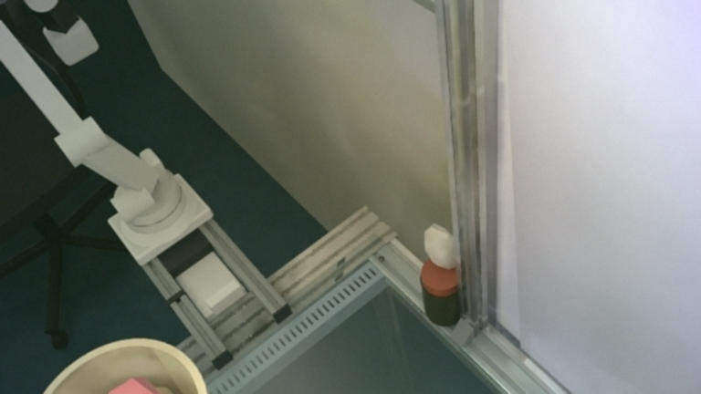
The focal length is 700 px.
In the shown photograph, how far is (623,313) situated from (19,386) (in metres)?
1.83

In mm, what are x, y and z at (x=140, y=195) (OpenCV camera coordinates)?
(-342, -2, 1140)

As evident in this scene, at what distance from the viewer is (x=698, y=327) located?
2.091 feet

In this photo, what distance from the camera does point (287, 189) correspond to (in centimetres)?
227.8

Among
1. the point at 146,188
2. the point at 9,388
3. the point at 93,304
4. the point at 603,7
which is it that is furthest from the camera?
the point at 93,304

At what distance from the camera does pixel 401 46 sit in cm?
108.7

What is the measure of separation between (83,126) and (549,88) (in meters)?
0.69

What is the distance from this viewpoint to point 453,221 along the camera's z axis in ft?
2.80

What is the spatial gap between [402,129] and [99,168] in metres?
0.52

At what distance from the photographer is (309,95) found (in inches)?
61.41

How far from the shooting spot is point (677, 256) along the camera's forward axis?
1.973ft

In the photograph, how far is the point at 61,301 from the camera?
7.122ft

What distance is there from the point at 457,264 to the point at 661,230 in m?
0.36

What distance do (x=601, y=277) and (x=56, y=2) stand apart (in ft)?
3.06

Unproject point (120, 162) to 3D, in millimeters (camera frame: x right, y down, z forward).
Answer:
(-354, -53, 1081)

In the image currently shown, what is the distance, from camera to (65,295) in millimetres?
2184

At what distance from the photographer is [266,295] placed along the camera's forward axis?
113.8cm

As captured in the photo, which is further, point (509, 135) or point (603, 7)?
point (509, 135)

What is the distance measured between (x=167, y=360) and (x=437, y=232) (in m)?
0.39

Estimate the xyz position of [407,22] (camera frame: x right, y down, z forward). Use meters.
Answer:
(0.084, -0.256, 1.027)

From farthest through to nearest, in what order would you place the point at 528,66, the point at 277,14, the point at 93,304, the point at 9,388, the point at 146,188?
1. the point at 93,304
2. the point at 9,388
3. the point at 277,14
4. the point at 146,188
5. the point at 528,66

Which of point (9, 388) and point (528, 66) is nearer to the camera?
point (528, 66)

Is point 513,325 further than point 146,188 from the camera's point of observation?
No
